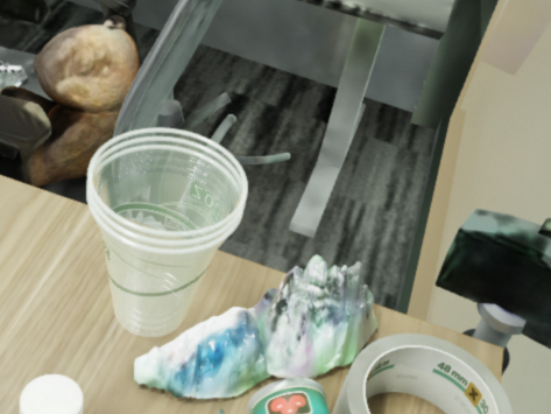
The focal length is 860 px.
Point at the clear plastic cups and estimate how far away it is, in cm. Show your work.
Location: (200, 196)
Edges: (87, 183), (248, 183)
Apparent size = 248 − 87 = 161 px
Physical size ≈ 9.5 cm
Distance = focal length × physical size ÷ apparent size = 860 × 9.5 ÷ 161 = 50.7 cm
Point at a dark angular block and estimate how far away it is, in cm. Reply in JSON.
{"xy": [494, 267], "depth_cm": 58.1}
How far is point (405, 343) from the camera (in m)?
0.545
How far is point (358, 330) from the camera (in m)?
0.582
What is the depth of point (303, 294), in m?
0.550
